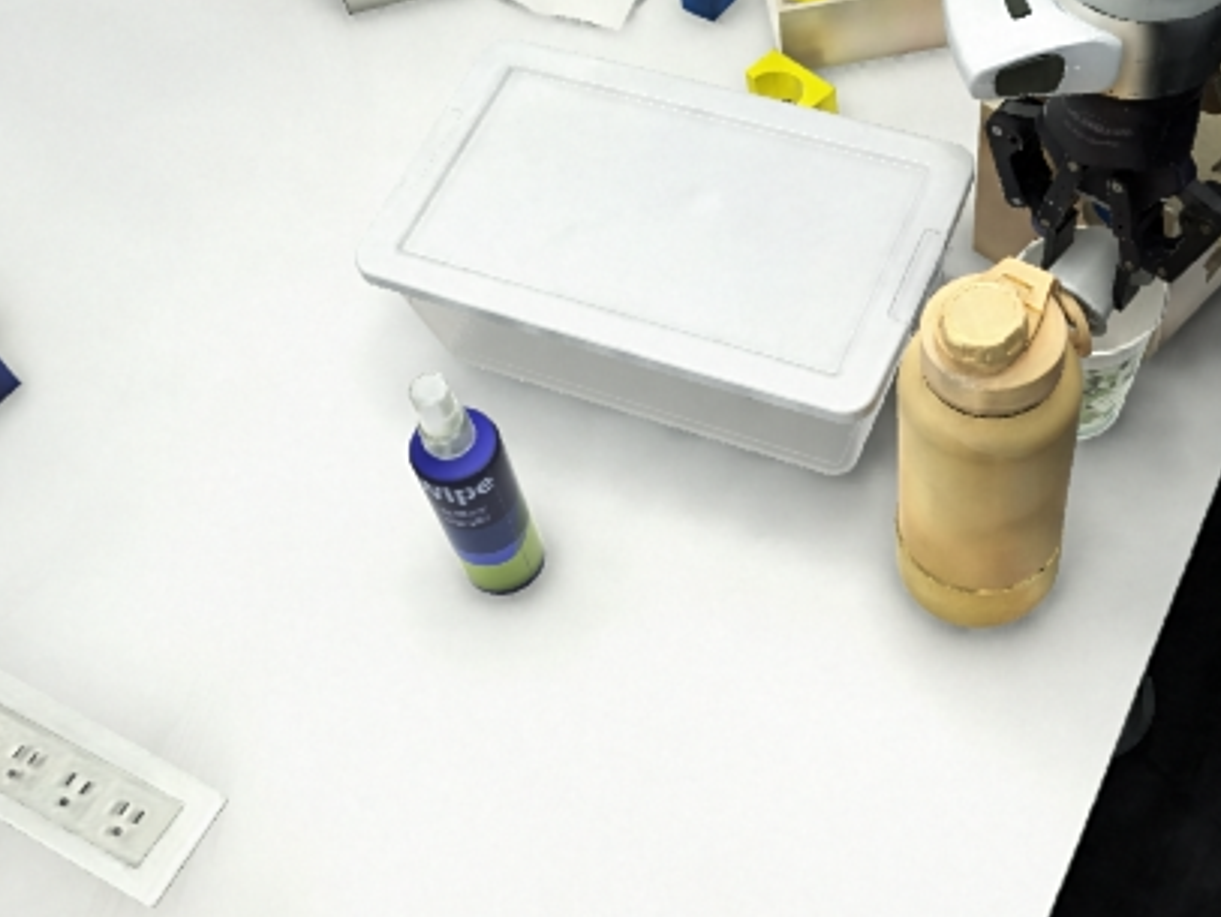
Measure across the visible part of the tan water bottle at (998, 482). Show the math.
Physical span ≈ 8.7 cm
Edge pixels: (899, 476), (1069, 487)
Span in pixels = √((1069 - 899)² + (487 - 476)²) = 170 px
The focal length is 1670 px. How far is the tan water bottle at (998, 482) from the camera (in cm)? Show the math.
Depth = focal length · physical span / span in pixels = 1670 · 8.7 / 170 = 85.5 cm
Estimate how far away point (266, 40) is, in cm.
129.2
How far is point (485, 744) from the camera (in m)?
0.96
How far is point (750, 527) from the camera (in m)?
1.02
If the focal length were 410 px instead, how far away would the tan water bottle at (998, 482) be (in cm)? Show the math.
Depth = focal length · physical span / span in pixels = 410 · 8.7 / 170 = 21.0 cm
